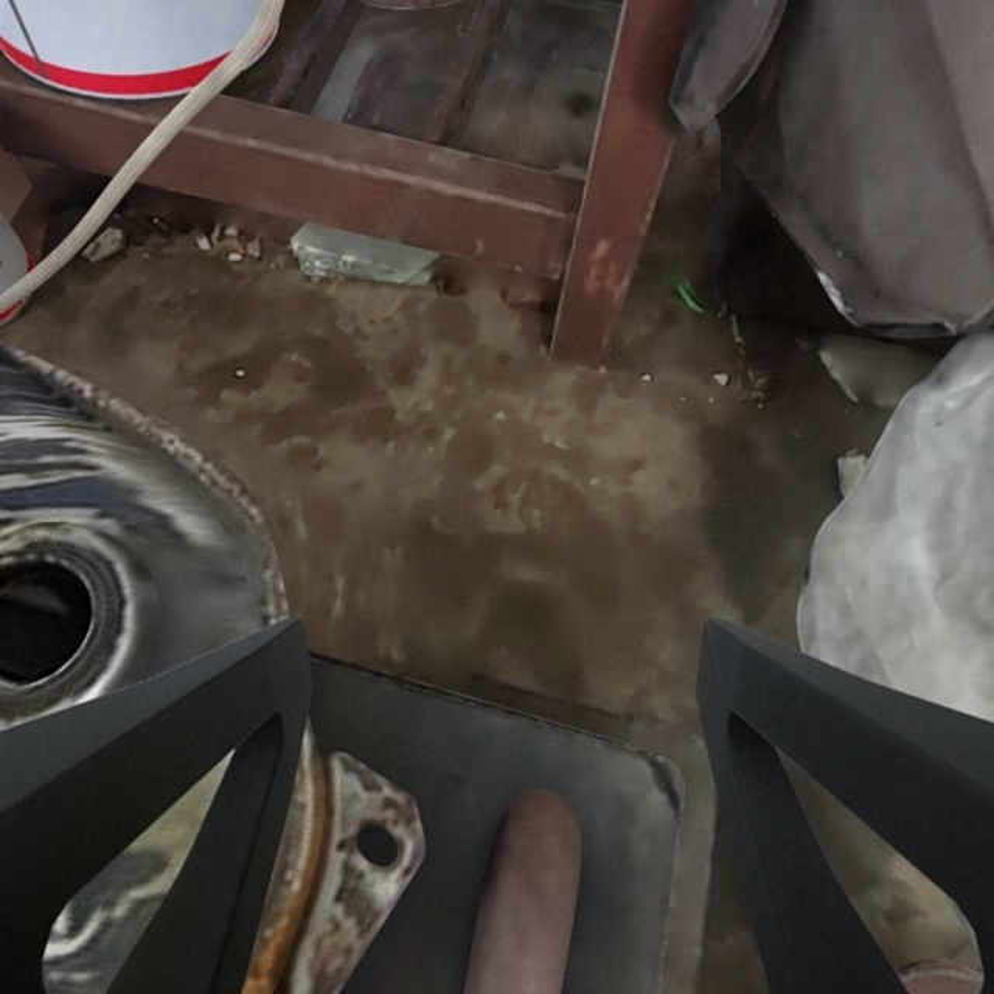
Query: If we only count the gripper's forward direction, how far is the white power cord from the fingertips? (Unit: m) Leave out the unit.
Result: 0.272
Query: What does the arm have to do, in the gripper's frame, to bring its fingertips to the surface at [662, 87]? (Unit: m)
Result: 0.088 to the right, 0.112 up and 0.356 forward
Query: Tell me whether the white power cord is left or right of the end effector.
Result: left
